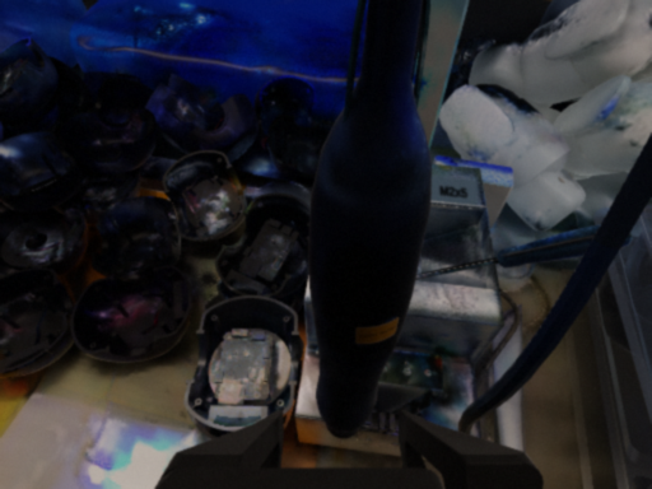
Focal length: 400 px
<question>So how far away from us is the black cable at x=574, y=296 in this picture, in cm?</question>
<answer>Estimated at 8.6 centimeters.</answer>
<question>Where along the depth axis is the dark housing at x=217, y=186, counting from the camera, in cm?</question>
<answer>Its depth is about 47.6 centimeters.</answer>
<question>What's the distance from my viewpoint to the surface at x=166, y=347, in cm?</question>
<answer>36.1 centimeters or so.</answer>
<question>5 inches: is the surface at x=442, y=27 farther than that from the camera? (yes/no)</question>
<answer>Yes.</answer>
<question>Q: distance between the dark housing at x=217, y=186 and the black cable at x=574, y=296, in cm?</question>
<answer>My estimate is 43.7 centimeters.</answer>
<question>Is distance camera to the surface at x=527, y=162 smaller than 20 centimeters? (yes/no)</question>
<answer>No.</answer>
